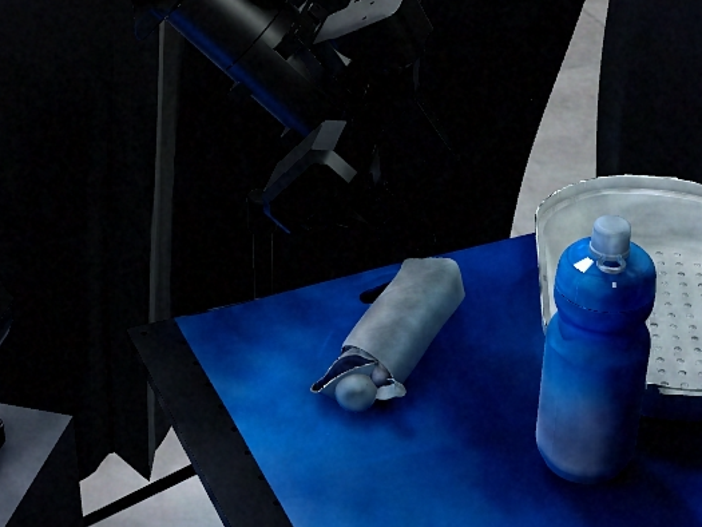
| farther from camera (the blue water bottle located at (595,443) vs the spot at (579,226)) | the spot at (579,226) |
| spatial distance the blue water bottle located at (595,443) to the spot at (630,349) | 8 centimeters |
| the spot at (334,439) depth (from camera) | 121 centimeters |
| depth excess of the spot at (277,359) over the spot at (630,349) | 19 centimeters |
